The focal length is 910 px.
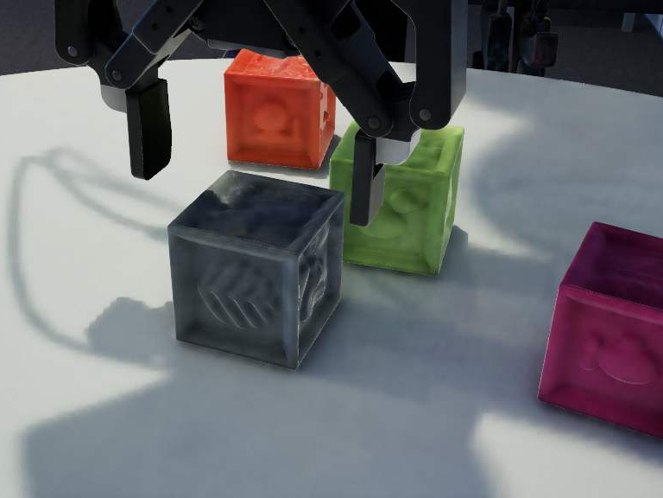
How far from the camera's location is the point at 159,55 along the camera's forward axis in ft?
1.08

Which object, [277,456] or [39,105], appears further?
[39,105]

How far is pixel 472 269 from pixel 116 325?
0.17 metres

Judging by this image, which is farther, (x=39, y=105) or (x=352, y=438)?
(x=39, y=105)

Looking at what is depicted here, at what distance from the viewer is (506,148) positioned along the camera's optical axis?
21.25 inches

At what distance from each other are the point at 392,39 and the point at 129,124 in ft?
2.30

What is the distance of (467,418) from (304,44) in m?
0.15

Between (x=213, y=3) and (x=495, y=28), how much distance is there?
0.46m

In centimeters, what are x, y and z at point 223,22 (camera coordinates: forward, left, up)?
(31.2, 3.7, 7.8)

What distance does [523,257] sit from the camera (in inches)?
17.19

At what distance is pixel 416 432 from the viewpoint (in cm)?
33.2

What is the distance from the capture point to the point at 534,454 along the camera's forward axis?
32.4 cm

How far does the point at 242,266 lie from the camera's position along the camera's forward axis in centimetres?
34.5

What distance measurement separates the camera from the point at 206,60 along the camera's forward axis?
0.65m

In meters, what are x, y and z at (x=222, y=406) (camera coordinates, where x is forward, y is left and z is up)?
(0.341, 0.041, -0.059)

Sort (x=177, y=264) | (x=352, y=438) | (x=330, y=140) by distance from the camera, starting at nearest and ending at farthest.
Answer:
(x=352, y=438) < (x=177, y=264) < (x=330, y=140)

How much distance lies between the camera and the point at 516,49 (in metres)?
0.74
